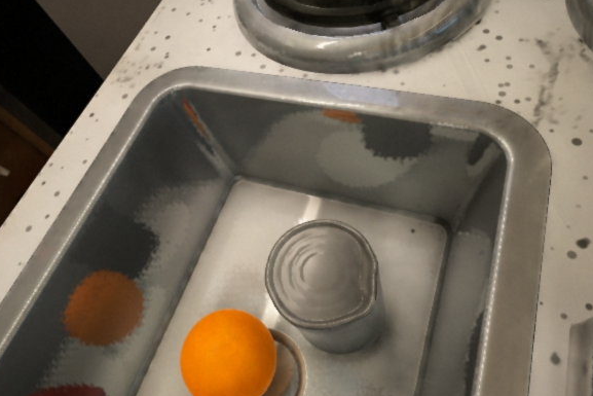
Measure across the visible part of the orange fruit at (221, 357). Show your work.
True size ≈ 4.1 cm
Endpoints: (180, 357), (276, 357)
Size in the image = 276 − 180 = 96 px
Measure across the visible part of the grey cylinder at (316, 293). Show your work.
True size ≈ 4.0 cm
Endpoints: (279, 312), (378, 263)
Size in the image = √((378 − 279)² + (312 − 263)²) = 110 px
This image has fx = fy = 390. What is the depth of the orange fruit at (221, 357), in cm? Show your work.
Depth = focal length × true size / size in the image = 390 × 4.1 / 96 = 16.7 cm
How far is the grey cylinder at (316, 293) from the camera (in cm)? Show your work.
Depth = focal length × true size / size in the image = 390 × 4.0 / 110 = 14.2 cm
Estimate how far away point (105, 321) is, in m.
0.179
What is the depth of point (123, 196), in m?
0.182
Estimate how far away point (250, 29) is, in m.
0.194
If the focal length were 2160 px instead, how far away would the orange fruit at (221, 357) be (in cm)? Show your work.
Depth = focal length × true size / size in the image = 2160 × 4.1 / 96 = 92.2 cm
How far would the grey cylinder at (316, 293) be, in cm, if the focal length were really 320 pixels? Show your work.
Depth = focal length × true size / size in the image = 320 × 4.0 / 110 = 11.6 cm
